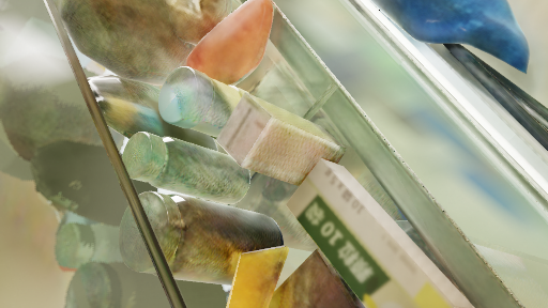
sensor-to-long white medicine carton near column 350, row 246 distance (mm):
432
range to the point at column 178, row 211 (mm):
435
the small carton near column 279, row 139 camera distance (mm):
444
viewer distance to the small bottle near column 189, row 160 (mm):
495
